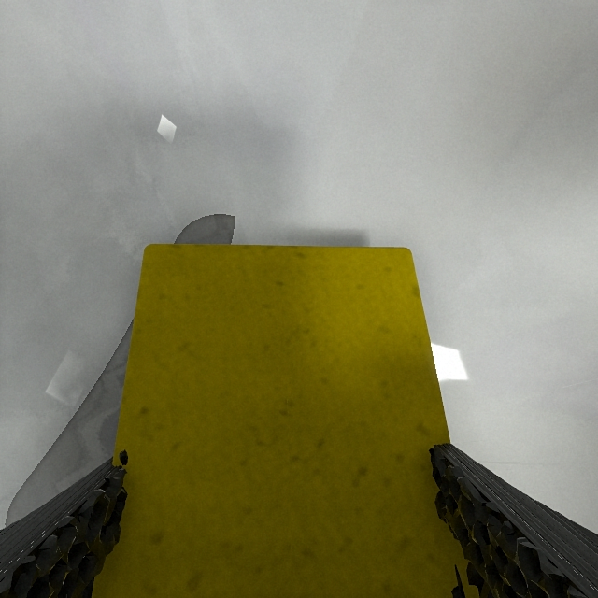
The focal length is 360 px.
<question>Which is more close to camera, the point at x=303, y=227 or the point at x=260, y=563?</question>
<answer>point at x=260, y=563</answer>
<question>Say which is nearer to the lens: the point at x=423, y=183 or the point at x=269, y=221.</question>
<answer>point at x=423, y=183</answer>
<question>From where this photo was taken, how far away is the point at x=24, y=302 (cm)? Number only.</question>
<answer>11.4</answer>
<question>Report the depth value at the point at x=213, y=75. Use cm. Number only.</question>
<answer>12.2</answer>
